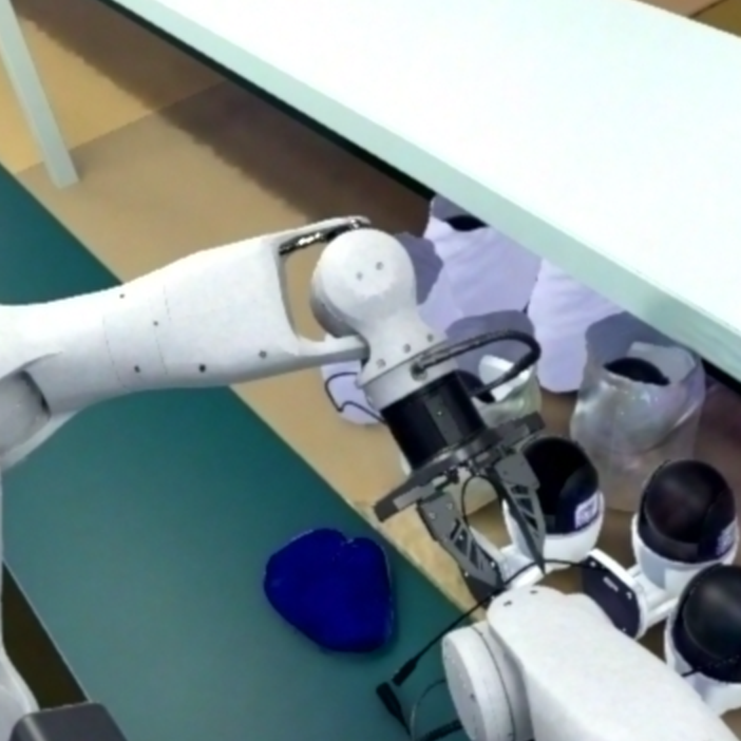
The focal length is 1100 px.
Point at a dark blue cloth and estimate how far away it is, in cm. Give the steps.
Pixel: (339, 572)
Edges: (264, 590), (390, 590)
Size in pixels = 390 − 264 = 126 px
Physical size ≈ 14.7 cm
Distance from the camera = focal length × physical size / size in pixels = 1100 × 14.7 / 126 = 128.3 cm
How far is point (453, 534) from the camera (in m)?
0.85
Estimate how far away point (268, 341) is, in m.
0.82
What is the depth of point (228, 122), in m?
2.15
